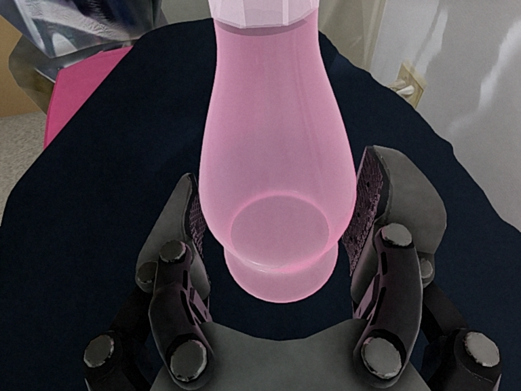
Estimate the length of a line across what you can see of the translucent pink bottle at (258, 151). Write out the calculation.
True span ≈ 4.8 cm
Opposite edges: (201, 151), (350, 151)
Apparent span = 350 - 201 = 149 px
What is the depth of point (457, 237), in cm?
19.1
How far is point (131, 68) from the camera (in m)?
0.358
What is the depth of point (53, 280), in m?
0.198
